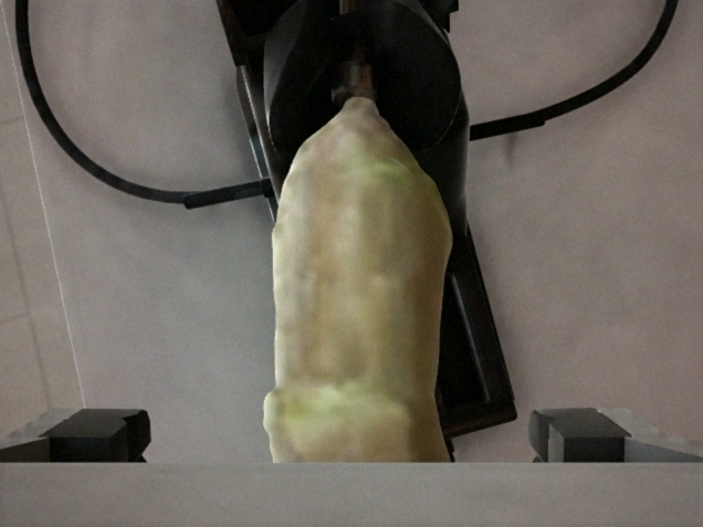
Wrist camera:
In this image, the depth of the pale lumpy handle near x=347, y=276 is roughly 12.8 cm.
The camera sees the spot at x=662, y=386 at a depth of 25.2 cm.
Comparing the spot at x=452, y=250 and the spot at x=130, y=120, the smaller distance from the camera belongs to the spot at x=452, y=250.
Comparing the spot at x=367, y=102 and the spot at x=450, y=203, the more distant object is the spot at x=450, y=203.
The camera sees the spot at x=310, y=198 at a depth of 13.7 cm.
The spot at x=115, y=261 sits 25.7 cm from the camera.
